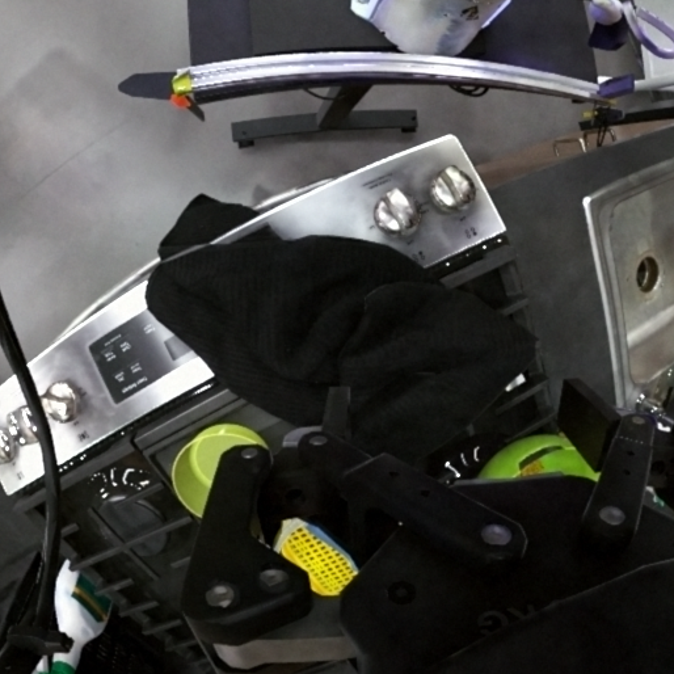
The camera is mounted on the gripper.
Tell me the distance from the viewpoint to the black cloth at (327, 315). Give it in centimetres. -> Approximately 40.5 centimetres.
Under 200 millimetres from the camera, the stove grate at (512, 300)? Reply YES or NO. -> NO
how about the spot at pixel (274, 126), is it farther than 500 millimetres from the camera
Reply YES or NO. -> YES
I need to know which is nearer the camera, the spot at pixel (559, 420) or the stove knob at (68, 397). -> The spot at pixel (559, 420) is nearer.
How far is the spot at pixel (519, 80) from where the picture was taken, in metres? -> I'd estimate 0.439 metres.
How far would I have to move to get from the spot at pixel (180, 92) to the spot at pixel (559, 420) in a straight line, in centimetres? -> It's about 48.1 centimetres.
